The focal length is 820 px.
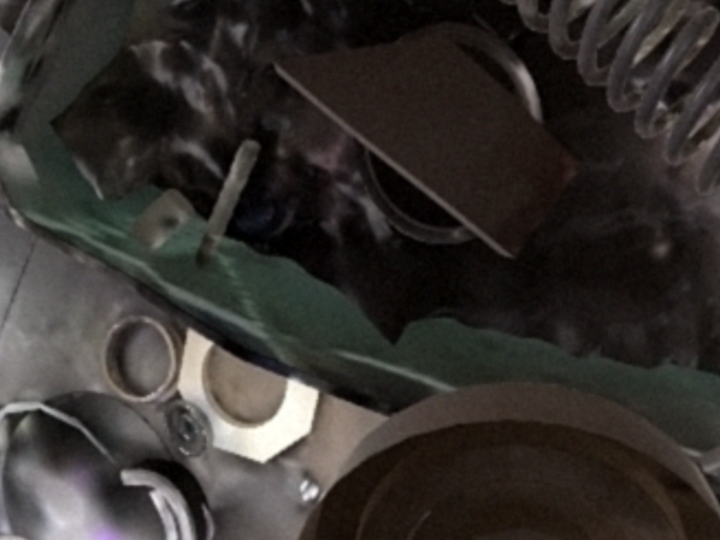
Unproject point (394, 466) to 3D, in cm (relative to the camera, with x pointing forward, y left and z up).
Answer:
(9.5, -0.4, -2.3)

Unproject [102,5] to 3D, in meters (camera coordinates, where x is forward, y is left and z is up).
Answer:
(0.362, 0.124, 0.121)

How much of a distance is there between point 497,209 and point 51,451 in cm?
37.7

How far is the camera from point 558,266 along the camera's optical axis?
1.098 ft

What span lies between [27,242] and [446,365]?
1.100ft

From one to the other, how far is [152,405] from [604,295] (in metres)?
0.310

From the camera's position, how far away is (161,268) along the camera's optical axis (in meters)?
0.339

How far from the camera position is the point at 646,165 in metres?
0.330

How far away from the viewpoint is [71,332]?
529 mm

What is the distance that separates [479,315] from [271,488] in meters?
0.224

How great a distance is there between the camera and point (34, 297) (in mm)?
536

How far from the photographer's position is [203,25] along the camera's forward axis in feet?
1.161

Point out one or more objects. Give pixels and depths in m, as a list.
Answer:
- dark coil spring (650, 12): 0.255 m
- octagonal ring (242, 444): 0.490 m

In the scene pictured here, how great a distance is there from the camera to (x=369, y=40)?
336 millimetres

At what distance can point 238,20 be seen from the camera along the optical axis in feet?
1.109
